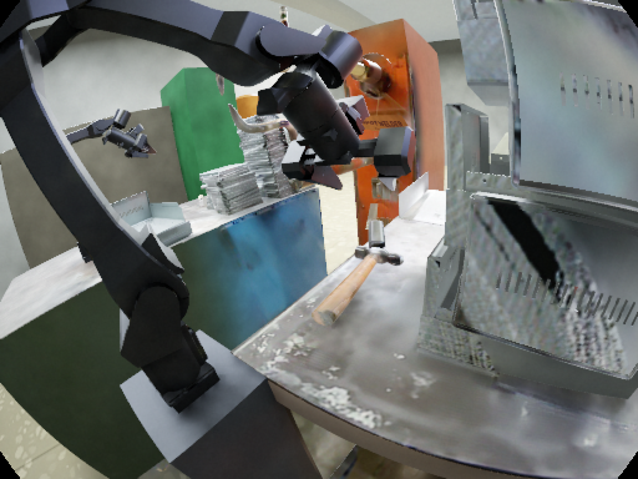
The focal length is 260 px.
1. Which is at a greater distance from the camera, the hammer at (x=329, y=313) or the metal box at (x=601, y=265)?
hammer
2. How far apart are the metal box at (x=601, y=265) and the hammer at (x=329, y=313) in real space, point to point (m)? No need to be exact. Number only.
0.27
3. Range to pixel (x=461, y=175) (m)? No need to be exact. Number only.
0.16
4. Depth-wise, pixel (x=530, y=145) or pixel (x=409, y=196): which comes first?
pixel (x=530, y=145)
